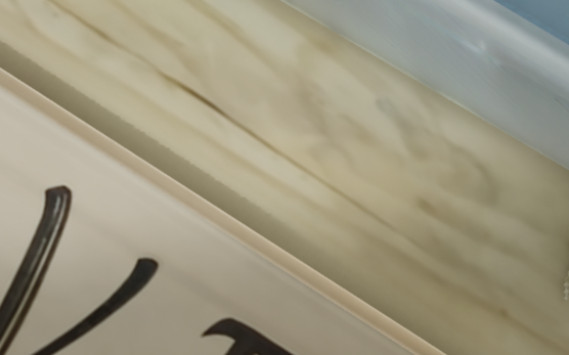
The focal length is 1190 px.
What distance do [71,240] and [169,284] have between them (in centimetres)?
2.1

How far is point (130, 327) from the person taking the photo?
0.232 metres

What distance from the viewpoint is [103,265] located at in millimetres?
233

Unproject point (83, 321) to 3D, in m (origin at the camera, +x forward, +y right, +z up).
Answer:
(0.231, -0.039, -0.028)

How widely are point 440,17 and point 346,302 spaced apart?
0.196 ft

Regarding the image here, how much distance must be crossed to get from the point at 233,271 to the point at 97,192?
0.103 feet

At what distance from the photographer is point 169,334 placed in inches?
9.18

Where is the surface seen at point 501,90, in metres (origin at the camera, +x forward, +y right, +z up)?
(0.253, 0.046, 0.018)

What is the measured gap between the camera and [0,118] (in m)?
0.234

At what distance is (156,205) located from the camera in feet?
0.776

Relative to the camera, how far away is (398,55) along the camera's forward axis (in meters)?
0.264

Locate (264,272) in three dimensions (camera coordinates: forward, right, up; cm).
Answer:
(23.8, -0.4, -1.9)

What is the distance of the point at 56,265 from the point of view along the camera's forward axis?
23.2cm

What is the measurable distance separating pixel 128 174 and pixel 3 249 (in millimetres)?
28

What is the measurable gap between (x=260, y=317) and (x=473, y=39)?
6.9cm

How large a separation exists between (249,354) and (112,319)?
1.10 inches

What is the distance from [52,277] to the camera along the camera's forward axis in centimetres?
23.1

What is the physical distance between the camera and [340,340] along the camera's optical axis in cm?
23.8
